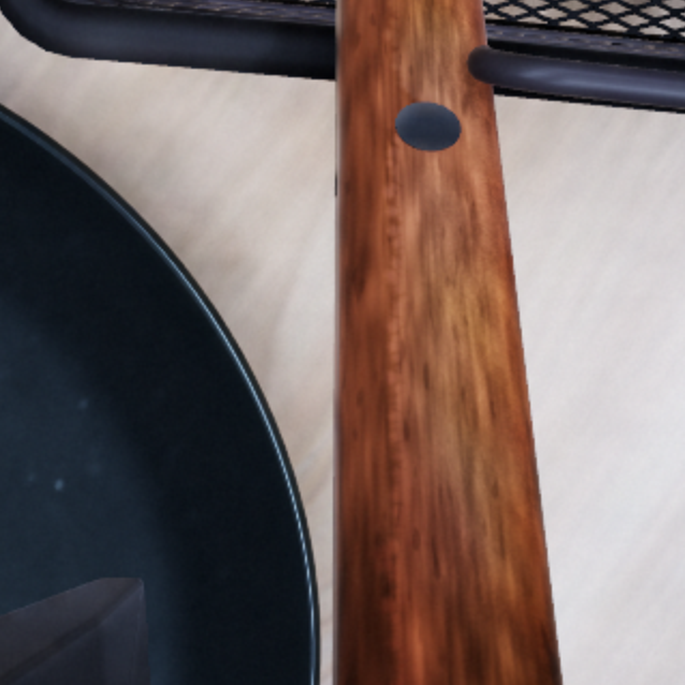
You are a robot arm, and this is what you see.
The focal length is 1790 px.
- Give the 3D distance separating the surface at (340, 421) and the surface at (254, 610).
- The straight-line distance between the surface at (340, 421) and the surface at (254, 610) is 17.0 cm.
- How far does the surface at (533, 263) lie from the point of view of this shot?
- The surface at (533, 263) is at a depth of 31.1 cm.
- Does the surface at (340, 421) or the surface at (136, 413) sit farther from the camera?
- Between the surface at (340, 421) and the surface at (136, 413), the one lying at greater depth is the surface at (136, 413).
